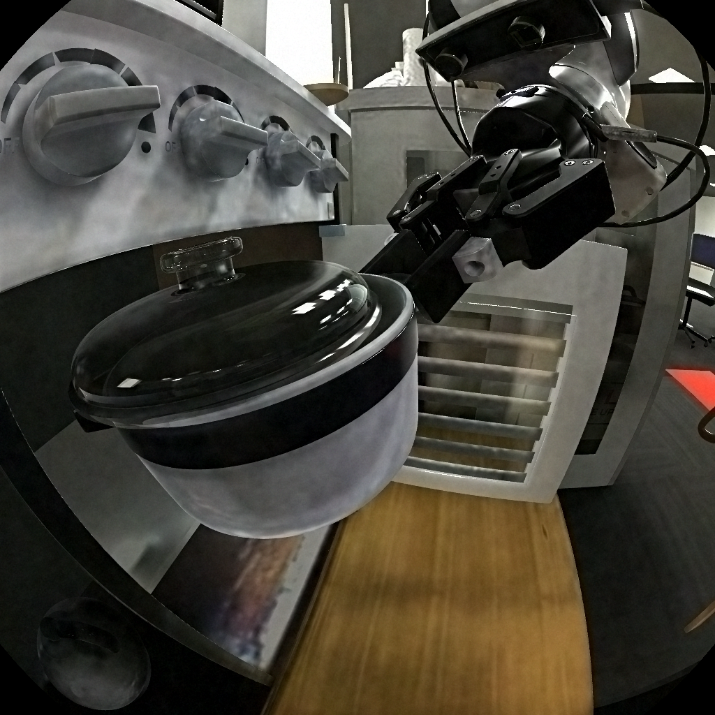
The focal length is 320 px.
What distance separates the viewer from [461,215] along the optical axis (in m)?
0.159

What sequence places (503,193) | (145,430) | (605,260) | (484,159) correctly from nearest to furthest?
(145,430) < (503,193) < (484,159) < (605,260)

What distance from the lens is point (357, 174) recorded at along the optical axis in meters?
0.582

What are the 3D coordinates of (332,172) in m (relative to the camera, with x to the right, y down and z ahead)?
(-0.020, -0.150, 0.225)

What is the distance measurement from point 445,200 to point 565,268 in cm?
14.8

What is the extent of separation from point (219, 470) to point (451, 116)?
702mm

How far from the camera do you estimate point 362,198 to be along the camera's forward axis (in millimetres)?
604

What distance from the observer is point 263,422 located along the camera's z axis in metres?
0.064

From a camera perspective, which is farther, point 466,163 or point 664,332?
point 664,332

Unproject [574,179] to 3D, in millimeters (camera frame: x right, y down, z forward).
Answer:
(87, -71, 91)

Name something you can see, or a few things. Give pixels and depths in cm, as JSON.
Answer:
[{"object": "stove knob", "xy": [288, 160], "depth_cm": 16.3}, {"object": "black pot lid", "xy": [236, 327], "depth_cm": 6.5}, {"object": "black lidded grey pot", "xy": [210, 461], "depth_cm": 6.5}]

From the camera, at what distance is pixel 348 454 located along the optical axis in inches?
3.15

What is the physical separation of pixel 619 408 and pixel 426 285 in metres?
0.910

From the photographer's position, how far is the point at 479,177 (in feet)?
0.473

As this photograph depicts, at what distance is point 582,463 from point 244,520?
1.034m

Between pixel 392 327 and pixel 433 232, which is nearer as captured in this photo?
pixel 392 327

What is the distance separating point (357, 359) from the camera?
7.2cm

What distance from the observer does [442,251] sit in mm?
120
